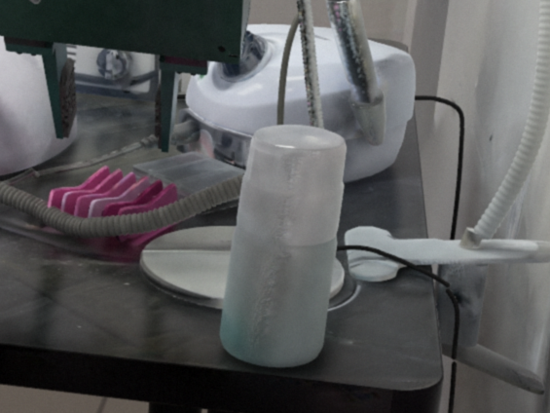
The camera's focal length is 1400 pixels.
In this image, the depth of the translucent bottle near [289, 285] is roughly 59.8 cm.
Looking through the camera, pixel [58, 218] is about 74.2 cm away.
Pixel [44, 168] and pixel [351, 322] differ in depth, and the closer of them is pixel [351, 322].
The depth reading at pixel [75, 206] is 74.3 cm.
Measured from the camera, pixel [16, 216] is 76.4 cm away.
